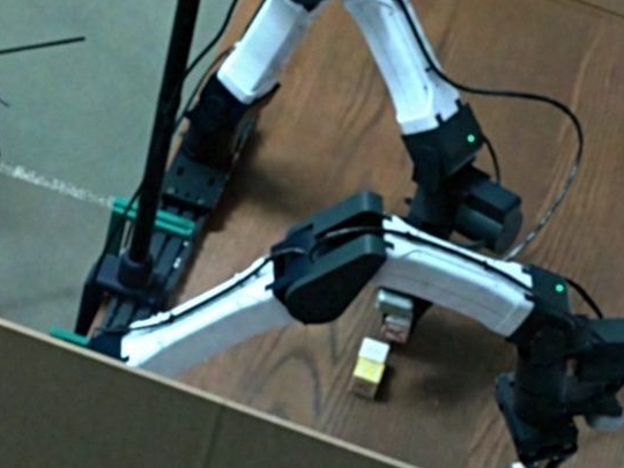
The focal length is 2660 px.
> Need the farther of the point at <132, 359> and the point at <364, 110> from the camera.
the point at <364, 110>
> how much further back is the point at <175, 209> compared to the point at <176, 459>
1.15 m
> Depth estimate for the point at <14, 373>, please.
2.05 m
> From where the camera stands, is the point at <306, 442> or the point at <428, 453> closer?
the point at <306, 442>
